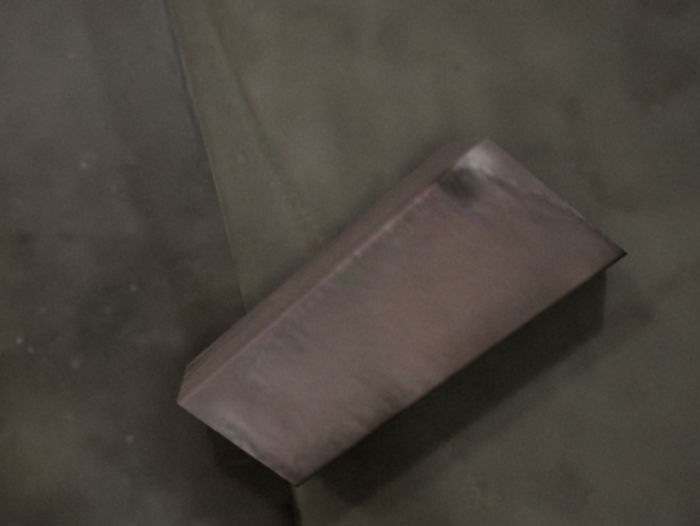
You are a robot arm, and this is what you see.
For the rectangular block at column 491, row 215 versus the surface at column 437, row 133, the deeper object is the surface at column 437, row 133.
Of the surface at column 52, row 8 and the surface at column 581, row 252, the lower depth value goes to the surface at column 581, row 252.
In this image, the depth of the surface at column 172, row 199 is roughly 35.5 centimetres.
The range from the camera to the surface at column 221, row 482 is 34.8 centimetres.
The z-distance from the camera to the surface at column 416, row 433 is 35.0 centimetres.
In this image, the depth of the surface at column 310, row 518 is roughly 34.7 centimetres.
